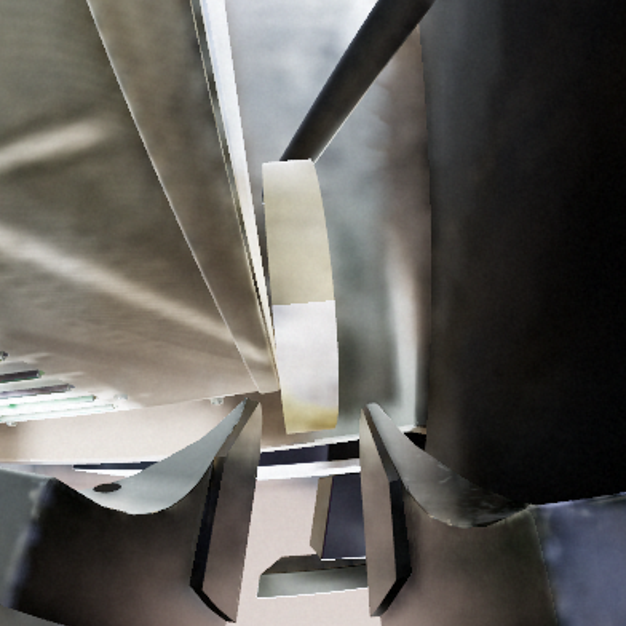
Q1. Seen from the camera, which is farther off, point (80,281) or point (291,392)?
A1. Point (291,392).

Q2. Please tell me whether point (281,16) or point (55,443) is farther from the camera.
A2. Point (281,16).

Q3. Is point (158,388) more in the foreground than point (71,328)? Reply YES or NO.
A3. NO.

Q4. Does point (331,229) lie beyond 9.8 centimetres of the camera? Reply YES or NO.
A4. YES.

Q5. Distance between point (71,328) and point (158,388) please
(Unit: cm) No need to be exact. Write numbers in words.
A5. Seven centimetres.

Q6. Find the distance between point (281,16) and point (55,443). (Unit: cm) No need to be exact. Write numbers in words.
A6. Thirty centimetres.

